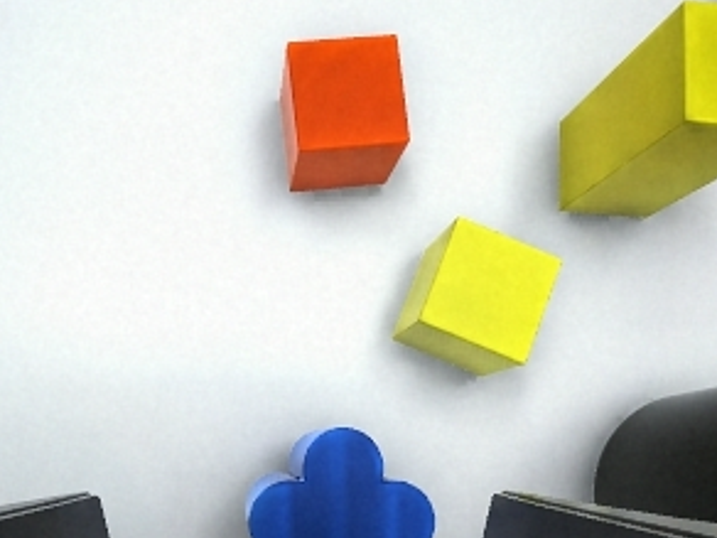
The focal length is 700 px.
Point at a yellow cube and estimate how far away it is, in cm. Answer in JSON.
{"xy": [475, 276], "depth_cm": 17.7}
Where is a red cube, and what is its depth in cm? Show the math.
Pixel: (330, 146)
Edges: (337, 39), (350, 186)
Span in the image = sqrt((350 - 337)^2 + (186 - 39)^2) = 148 px
Real span ≈ 3.9 cm
Distance = focal length * real span / span in the image = 700 * 3.9 / 148 = 18.4 cm
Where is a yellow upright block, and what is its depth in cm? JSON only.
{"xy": [686, 82], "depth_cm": 15.4}
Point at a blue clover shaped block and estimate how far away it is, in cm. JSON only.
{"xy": [347, 499], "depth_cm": 15.8}
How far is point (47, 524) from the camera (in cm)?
8.0
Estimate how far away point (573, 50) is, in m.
0.218
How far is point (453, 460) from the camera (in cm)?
20.3
